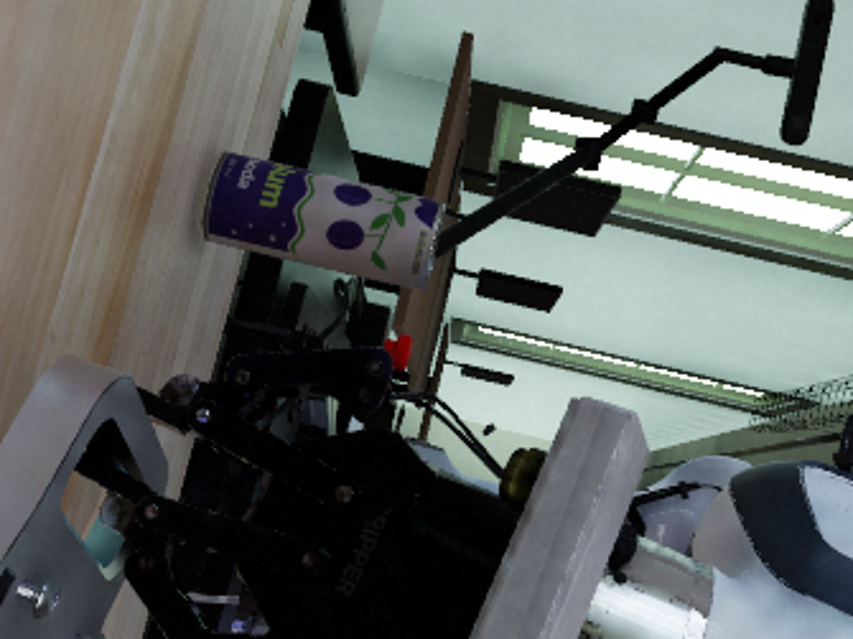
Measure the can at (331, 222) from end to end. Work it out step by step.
Actual size ≈ 13.5 cm
Edges: (198, 191), (434, 246)
Apparent size = √((434 - 198)² + (246 - 191)²) = 242 px
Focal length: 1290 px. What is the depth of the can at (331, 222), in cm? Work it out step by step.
Depth = focal length × actual size / apparent size = 1290 × 13.5 / 242 = 72.0 cm
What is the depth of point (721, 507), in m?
0.511
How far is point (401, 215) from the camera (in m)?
0.718
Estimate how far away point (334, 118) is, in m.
1.017
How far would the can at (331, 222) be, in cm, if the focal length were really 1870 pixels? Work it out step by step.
Depth = focal length × actual size / apparent size = 1870 × 13.5 / 242 = 104.3 cm
